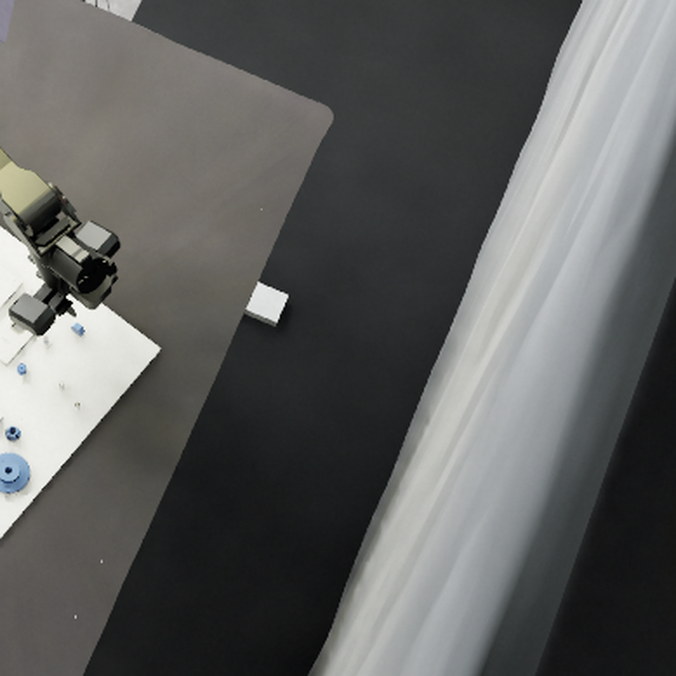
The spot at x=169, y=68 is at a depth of 10 feet.
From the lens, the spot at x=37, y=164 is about 10 feet away.
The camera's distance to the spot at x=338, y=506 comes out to 12 feet.
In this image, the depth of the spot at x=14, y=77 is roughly 10 feet.
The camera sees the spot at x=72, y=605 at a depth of 9 feet.
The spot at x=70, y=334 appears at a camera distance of 10 feet.
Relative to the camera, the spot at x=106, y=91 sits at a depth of 10 feet.
